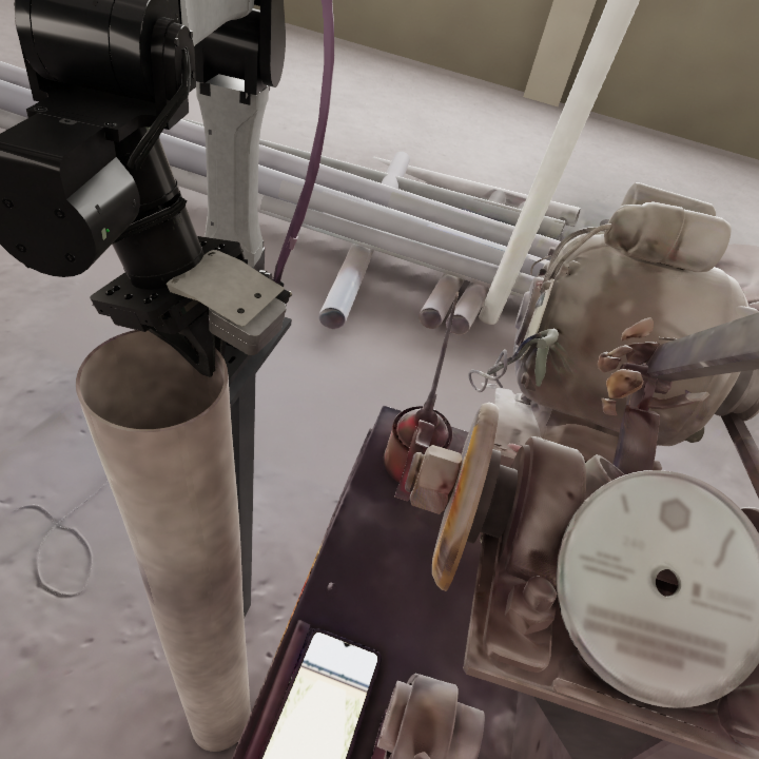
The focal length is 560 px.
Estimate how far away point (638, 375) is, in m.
0.386
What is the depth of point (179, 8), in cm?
34.2
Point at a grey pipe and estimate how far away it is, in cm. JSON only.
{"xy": [348, 292], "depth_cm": 240.3}
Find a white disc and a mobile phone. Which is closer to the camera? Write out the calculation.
White disc: pixel (642, 637), depth ≈ 28.7 cm
Mobile phone: pixel (320, 661), depth ≈ 54.2 cm
Depths: 28.7 < 54.2
Answer: white disc
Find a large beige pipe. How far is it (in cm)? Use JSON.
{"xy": [179, 473], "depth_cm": 45.4}
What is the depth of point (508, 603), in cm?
29.9
